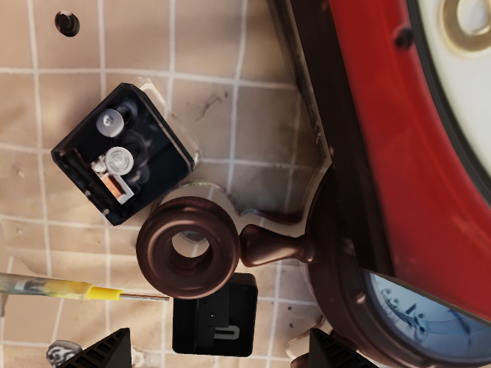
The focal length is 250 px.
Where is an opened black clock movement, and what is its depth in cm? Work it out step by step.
Position in the image: (130, 156)
Edge pixels: (84, 194), (164, 120)
Span in pixels = √((164 − 84)² + (194 − 120)²) = 109 px
Real span ≈ 6.3 cm
Distance from the camera = focal length × real span ÷ span in pixels = 250 × 6.3 ÷ 109 = 14.4 cm
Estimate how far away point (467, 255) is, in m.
0.10
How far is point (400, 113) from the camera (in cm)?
8.9
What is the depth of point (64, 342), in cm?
18.8
